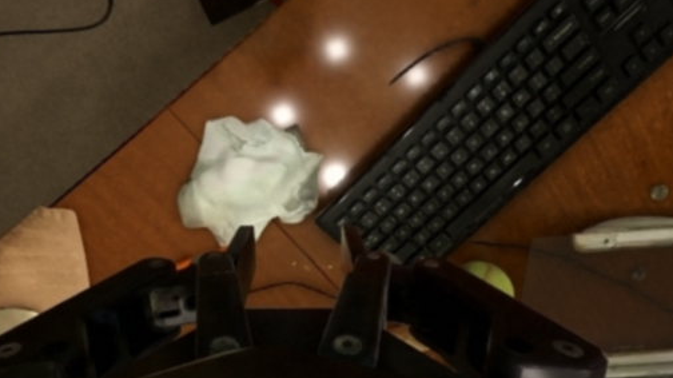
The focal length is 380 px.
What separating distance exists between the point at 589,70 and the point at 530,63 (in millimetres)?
63

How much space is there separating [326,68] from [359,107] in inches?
1.93

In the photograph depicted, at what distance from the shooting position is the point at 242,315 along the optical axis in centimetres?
8.7

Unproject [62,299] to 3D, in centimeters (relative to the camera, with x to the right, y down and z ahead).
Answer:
(-30.1, 12.1, 39.2)

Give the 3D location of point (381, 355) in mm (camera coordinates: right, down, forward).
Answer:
(10, 37, 84)

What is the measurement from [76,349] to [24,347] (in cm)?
1.2

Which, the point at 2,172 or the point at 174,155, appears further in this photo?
the point at 2,172

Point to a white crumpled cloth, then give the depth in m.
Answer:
(265,175), 0.376 m

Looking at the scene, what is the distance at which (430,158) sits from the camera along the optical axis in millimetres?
380

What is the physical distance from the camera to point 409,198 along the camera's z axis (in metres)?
0.385

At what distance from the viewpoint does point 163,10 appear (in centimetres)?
101.0

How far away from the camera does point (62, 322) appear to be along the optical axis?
88 mm

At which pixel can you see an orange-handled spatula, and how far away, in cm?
[3,322], 37.5 cm

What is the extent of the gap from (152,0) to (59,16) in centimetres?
25.4

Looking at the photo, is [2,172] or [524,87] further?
[2,172]

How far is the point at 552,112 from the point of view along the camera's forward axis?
1.255ft

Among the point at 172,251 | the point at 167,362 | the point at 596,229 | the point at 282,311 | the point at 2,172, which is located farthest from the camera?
the point at 2,172

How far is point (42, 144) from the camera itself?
41.85 inches

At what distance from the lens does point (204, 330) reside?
81 mm
